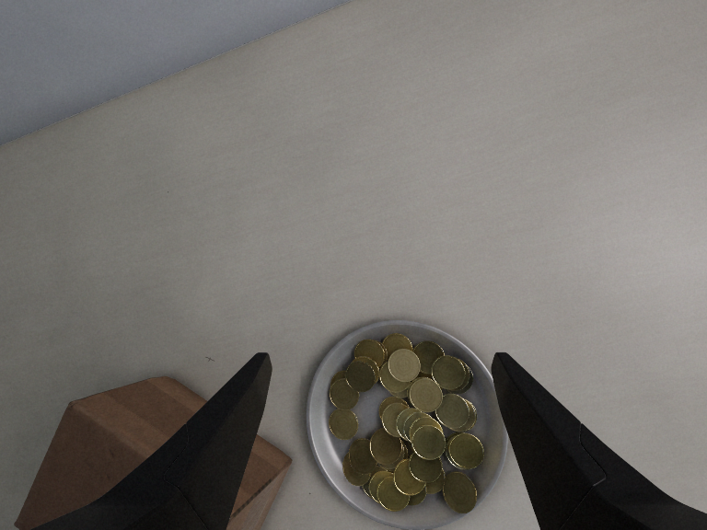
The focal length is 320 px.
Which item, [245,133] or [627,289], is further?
[245,133]

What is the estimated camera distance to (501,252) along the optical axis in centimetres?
31.7

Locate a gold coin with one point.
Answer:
[401,472]

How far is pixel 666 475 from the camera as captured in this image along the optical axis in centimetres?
26.5

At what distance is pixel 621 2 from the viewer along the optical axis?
29.9cm

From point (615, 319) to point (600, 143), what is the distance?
0.173 m

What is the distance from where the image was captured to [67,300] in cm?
47.5

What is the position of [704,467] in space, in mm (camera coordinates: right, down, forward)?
(311, 179, 257)

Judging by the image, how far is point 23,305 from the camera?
0.497 meters

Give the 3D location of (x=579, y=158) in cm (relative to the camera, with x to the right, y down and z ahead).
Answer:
(22.7, -10.6, 30.1)

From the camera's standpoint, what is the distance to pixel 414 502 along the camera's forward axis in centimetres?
31.9

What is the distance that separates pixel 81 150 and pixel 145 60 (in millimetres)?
170

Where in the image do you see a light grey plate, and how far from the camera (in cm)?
(333, 452), 34.9 cm

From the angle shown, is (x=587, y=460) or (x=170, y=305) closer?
(x=587, y=460)

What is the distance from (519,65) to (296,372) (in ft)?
1.354

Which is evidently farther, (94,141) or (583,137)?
(94,141)

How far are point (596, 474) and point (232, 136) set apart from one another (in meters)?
0.456

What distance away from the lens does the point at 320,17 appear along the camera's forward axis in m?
0.393

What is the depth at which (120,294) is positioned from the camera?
1.476ft
